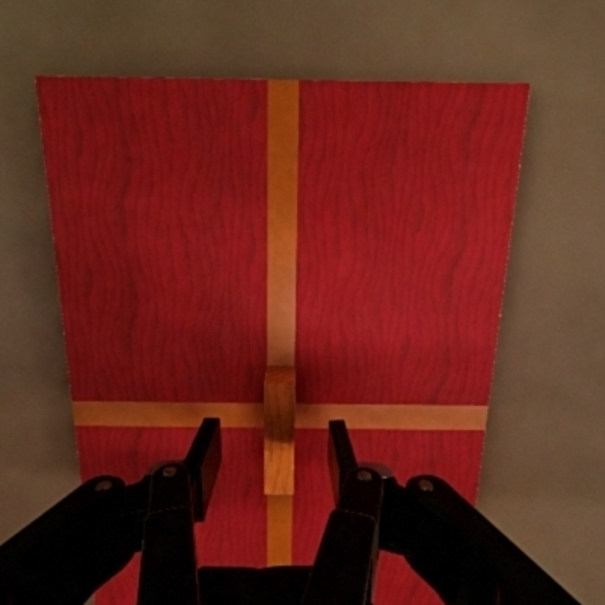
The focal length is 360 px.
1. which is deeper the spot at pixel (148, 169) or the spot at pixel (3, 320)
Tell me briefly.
The spot at pixel (3, 320), by depth.
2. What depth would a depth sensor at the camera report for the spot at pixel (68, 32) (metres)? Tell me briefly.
Its depth is about 0.177 m.
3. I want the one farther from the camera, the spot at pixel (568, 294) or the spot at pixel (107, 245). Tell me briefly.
The spot at pixel (568, 294) is further away.
